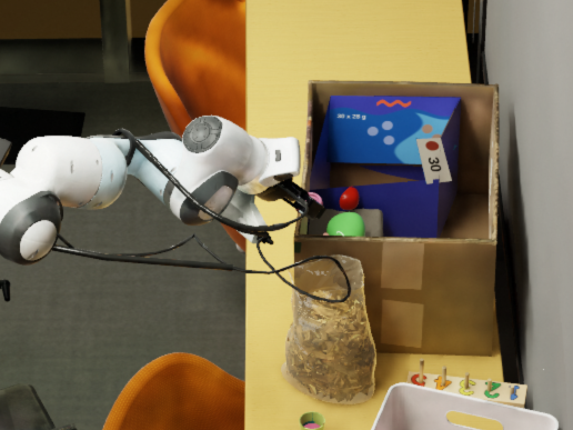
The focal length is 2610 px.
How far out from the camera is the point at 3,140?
4.439 meters

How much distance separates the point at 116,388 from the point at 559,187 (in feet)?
6.044

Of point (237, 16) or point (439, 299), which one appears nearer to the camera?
point (439, 299)

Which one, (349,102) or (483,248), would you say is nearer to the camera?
(483,248)

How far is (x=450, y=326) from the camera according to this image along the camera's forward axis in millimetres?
4618

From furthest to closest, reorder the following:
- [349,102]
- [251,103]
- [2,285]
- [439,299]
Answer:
[251,103], [349,102], [439,299], [2,285]

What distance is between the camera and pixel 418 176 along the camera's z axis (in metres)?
4.989

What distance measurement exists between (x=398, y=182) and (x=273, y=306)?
1.058 feet

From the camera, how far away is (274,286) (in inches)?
189.41

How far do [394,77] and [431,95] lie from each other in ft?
1.474

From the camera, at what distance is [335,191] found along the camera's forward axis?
4823 millimetres

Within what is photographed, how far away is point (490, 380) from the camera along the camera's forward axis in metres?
4.553

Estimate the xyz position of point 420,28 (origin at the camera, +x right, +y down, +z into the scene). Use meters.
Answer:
(0.278, -0.388, 5.442)

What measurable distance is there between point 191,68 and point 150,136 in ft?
3.893

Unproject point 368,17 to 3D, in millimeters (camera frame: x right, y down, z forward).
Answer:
(171, -414, 5475)

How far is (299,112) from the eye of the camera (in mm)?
5220

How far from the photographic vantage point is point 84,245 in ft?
19.909

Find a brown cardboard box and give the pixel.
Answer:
(459, 271)
